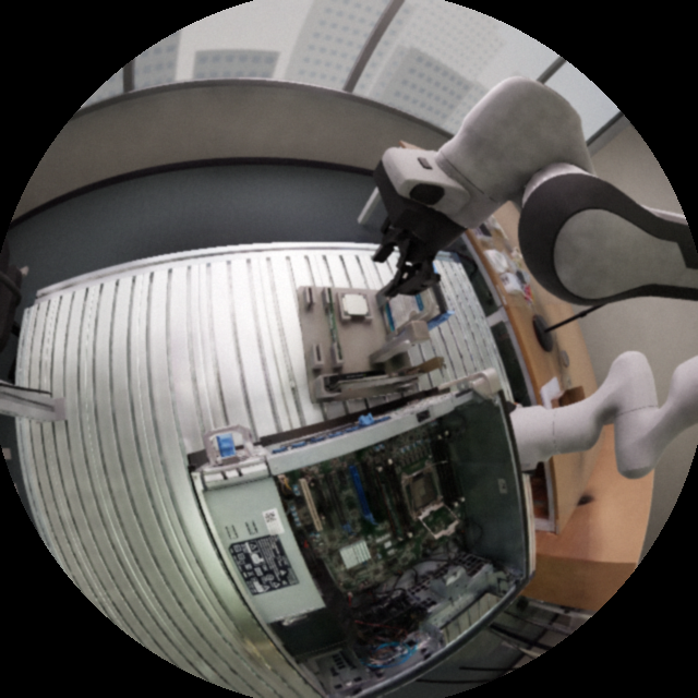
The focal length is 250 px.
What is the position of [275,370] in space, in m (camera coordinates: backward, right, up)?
(-0.394, -0.120, -0.035)

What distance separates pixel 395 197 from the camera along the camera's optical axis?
0.662 feet

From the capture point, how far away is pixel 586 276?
0.10 metres

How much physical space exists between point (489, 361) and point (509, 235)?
1148mm

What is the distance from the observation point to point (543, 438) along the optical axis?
407 mm

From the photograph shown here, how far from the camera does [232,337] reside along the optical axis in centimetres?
38.4

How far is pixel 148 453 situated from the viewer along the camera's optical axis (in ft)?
0.89

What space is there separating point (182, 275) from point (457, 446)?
0.61 m

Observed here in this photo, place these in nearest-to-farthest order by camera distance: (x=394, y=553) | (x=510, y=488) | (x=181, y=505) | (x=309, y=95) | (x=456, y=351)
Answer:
(x=181, y=505) < (x=510, y=488) < (x=394, y=553) < (x=456, y=351) < (x=309, y=95)

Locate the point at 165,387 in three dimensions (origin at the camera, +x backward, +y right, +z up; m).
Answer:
(-0.314, -0.289, -0.061)

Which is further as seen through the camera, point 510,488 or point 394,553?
point 394,553

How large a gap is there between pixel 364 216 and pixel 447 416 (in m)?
1.73

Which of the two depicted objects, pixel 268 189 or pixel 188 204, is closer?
pixel 188 204

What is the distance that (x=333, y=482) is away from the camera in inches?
13.16

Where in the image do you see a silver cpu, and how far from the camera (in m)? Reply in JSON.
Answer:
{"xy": [352, 302], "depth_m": 0.464}

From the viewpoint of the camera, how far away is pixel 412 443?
0.41 meters

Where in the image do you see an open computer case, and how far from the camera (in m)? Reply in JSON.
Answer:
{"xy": [326, 586], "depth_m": 0.197}

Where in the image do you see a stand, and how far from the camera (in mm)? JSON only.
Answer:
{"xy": [539, 328], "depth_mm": 921}

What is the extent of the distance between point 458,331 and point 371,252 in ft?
0.96

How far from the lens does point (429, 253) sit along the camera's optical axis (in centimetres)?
27.2
